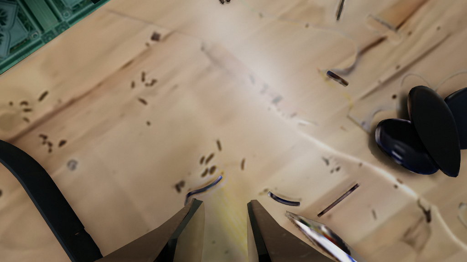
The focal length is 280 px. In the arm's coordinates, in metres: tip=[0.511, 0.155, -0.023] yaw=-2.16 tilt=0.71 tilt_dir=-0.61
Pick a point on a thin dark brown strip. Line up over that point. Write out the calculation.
Thin dark brown strip: at (351, 189)
Where the gripper would land: (225, 174)
Offset right in the picture ≈ 0.086 m
Offset up in the picture ≈ -0.010 m
Picture right, in the arm's axes = (cos(yaw), sin(yaw)) = (cos(-2.16), sin(-2.16)) = (-0.556, -0.831)
Picture up, in the arm's axes = (-sin(yaw), cos(yaw)) = (0.831, -0.556)
Move = offset right × picture right + offset up × picture up = 0.086 × (-0.556, -0.831) + (-0.010) × (0.831, -0.556) = (-0.056, -0.066) m
Goal = tip + move = (0.511, 0.155) + (-0.056, -0.066) = (0.455, 0.089) m
Length of the move = √((-0.056)² + (-0.066)²) = 0.087 m
Already lined up (within 0.02 m)? 0.087 ≥ 0.02, so no
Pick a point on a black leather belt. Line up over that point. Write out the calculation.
Black leather belt: at (54, 206)
Where the gripper would land: (225, 174)
Offset right in the picture ≈ -0.108 m
Offset up in the picture ≈ -0.017 m
Picture right, in the arm's axes = (cos(yaw), sin(yaw)) = (cos(-2.16), sin(-2.16)) = (-0.556, -0.831)
Picture up, in the arm's axes = (-sin(yaw), cos(yaw)) = (0.831, -0.556)
Move = offset right × picture right + offset up × picture up = -0.108 × (-0.556, -0.831) + (-0.017) × (0.831, -0.556) = (0.046, 0.099) m
Goal = tip + move = (0.511, 0.155) + (0.046, 0.099) = (0.557, 0.254) m
Length of the move = √(0.046² + 0.099²) = 0.109 m
Already lined up (within 0.02 m)? 0.109 ≥ 0.02, so no
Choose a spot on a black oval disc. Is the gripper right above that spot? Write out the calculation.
Black oval disc: at (423, 104)
Where the gripper would land: (225, 174)
Offset right in the picture ≈ 0.128 m
Offset up in the picture ≈ 0.047 m
Picture right, in the arm's axes = (cos(yaw), sin(yaw)) = (cos(-2.16), sin(-2.16)) = (-0.556, -0.831)
Picture up, in the arm's axes = (-sin(yaw), cos(yaw)) = (0.831, -0.556)
Move = offset right × picture right + offset up × picture up = 0.128 × (-0.556, -0.831) + 0.047 × (0.831, -0.556) = (-0.032, -0.133) m
Goal = tip + move = (0.511, 0.155) + (-0.032, -0.133) = (0.479, 0.022) m
Length of the move = √((-0.032)² + (-0.133)²) = 0.137 m
Lined up (within 0.02 m)? 0.137 ≥ 0.02, so no
